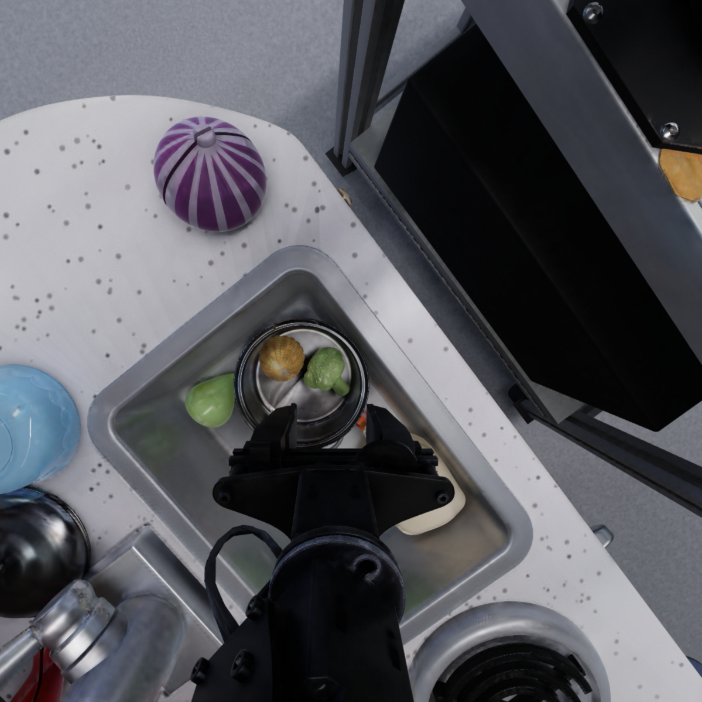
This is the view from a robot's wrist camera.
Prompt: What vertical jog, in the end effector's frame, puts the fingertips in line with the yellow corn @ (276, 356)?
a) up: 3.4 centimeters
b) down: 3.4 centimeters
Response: a

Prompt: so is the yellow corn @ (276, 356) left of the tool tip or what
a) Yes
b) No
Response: a

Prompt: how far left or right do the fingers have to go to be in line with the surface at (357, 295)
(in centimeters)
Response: Right: 1.6 centimeters

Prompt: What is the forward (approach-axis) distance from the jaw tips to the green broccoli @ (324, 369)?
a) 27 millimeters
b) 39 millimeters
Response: b

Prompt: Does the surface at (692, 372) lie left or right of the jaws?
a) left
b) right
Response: b

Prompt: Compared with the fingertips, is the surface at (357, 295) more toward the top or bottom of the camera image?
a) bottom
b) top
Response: b

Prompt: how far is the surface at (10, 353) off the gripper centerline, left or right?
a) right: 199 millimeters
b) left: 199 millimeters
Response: b

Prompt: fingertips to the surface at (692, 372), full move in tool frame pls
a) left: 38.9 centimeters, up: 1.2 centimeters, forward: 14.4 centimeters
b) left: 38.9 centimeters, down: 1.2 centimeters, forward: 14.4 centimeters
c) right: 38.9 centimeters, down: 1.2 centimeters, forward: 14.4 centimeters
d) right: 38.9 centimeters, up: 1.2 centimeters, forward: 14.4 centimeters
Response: c

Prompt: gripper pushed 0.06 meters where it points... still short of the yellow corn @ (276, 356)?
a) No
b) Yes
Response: a

